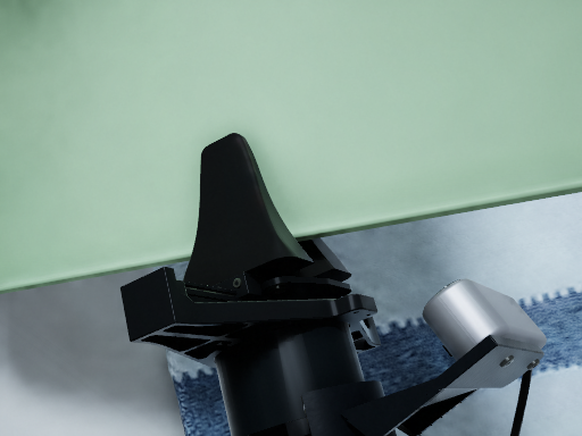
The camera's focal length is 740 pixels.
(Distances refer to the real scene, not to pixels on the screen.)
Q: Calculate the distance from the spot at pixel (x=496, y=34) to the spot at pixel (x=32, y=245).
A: Estimated: 259 millimeters.
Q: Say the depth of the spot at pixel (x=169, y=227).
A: Maybe 350 millimeters.
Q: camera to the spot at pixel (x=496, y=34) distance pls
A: Looks like 276 millimeters.
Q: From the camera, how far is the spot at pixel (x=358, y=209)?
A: Its depth is about 304 millimeters.
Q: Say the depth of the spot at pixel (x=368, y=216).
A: The depth is 295 millimeters.
